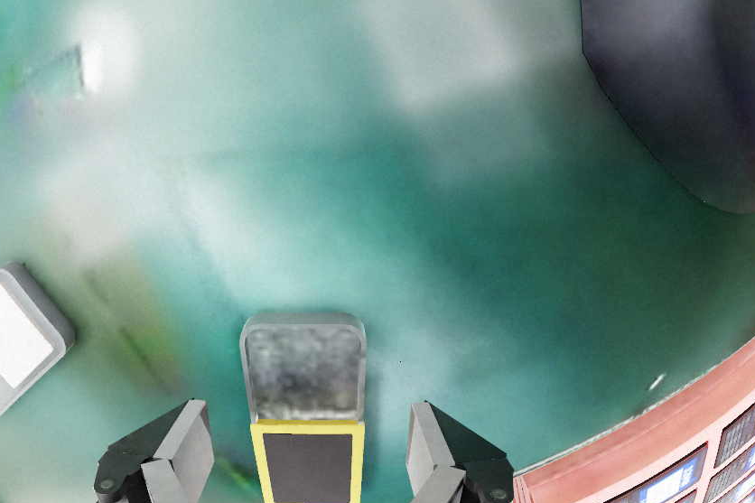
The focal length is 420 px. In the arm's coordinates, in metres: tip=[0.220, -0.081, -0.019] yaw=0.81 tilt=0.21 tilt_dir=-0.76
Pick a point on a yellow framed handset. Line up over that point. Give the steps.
Yellow framed handset: pixel (323, 426)
Where the gripper would land: (311, 394)
Gap right in the image ≈ 0.005 m
Gap up in the image ≈ -0.015 m
Image right, in the arm's axes = (cos(yaw), sin(yaw)) = (cos(0.81), sin(0.81)) = (0.689, 0.724)
Image up, in the arm's axes = (-sin(yaw), cos(yaw)) = (-0.724, 0.689)
Move = gap right · image right + gap up · image up = 0.005 · (0.689, 0.724) + (-0.015) · (-0.724, 0.689) = (0.014, -0.007) m
New position = tip + move = (0.220, -0.081) + (0.014, -0.007) = (0.234, -0.088) m
Distance to move = √(0.014² + (-0.007)²) = 0.016 m
Already lined up (within 0.02 m)? 0.016 < 0.02, so yes
